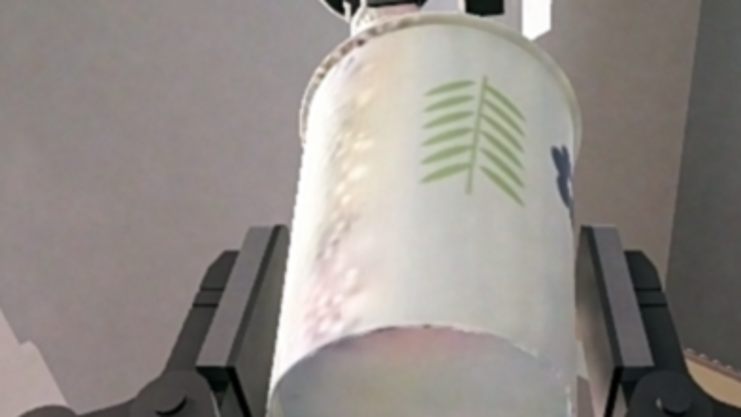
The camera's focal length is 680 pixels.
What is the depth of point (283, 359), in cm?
11.0
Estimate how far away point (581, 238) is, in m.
0.14
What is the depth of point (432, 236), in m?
0.11
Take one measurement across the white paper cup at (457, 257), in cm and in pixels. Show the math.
Real span ≈ 5.4 cm
Endpoints: (288, 255), (572, 259)
Span in pixels = √((572 - 288)² + (259 - 255)²) = 284 px
